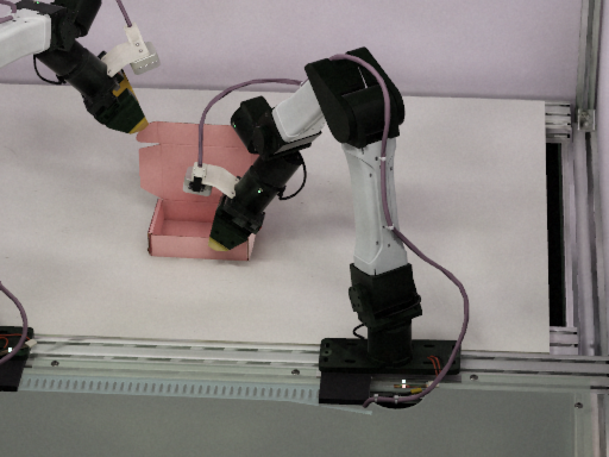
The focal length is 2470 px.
> The surface at (66, 175) vs the surface at (377, 242), which is nearer the lens?
the surface at (377, 242)
> Estimate the camera's range to the surface at (350, 338).
approx. 3.53 meters
> Which has the larger distance to the camera, the surface at (168, 45) or the surface at (449, 319)?
the surface at (168, 45)
> What depth does the camera see the surface at (95, 167) at?
approx. 3.95 meters
